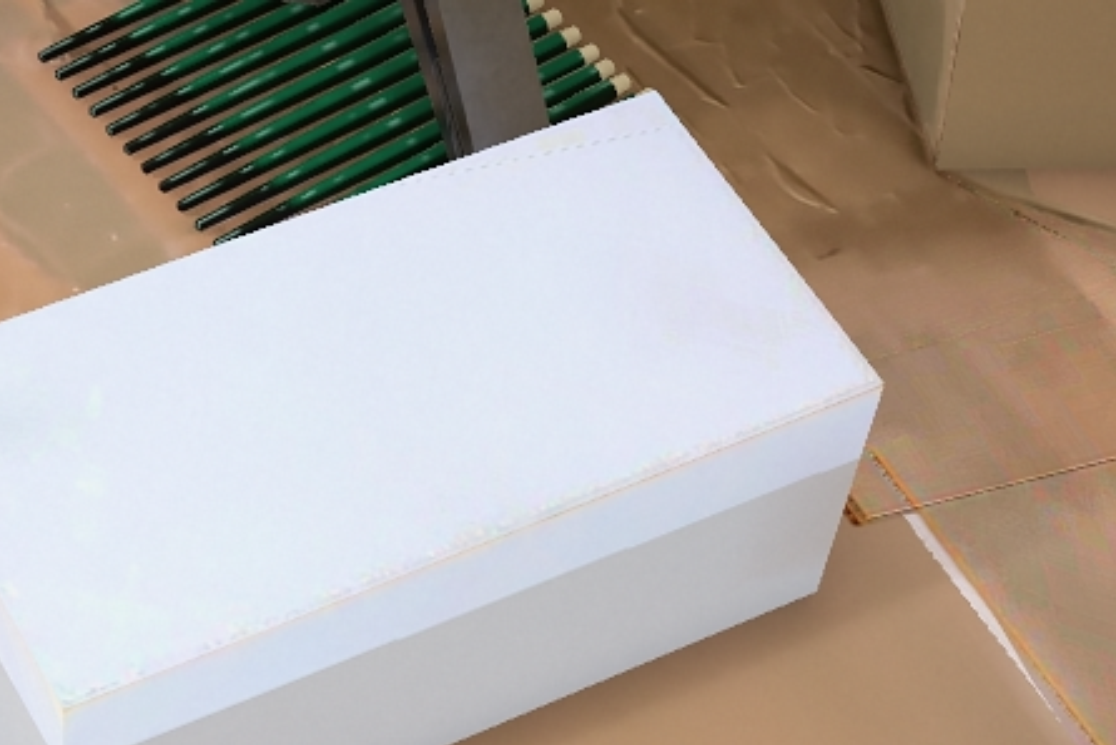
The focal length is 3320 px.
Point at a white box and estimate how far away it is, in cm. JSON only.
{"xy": [525, 432], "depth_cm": 77.3}
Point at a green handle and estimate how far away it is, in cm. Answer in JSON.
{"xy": [339, 46], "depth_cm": 95.7}
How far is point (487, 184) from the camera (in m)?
0.820
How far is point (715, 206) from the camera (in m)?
0.821
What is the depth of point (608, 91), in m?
0.952
